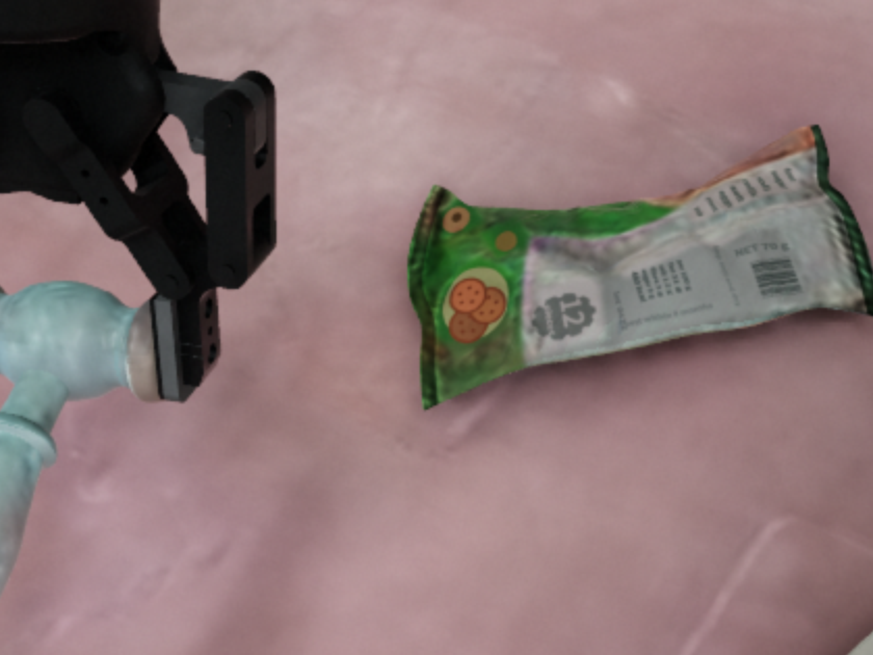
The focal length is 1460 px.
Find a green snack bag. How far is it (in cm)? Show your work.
Location: (587, 290)
Opposite edges: (411, 301), (852, 211)
Size in the image = sqrt((852 - 411)**2 + (301 - 211)**2) = 450 px
Physical size ~ 19.2 cm
Depth = focal length * physical size / size in the image = 1460 * 19.2 / 450 = 62.3 cm
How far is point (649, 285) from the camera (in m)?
0.585
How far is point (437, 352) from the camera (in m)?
0.583
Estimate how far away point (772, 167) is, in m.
0.648
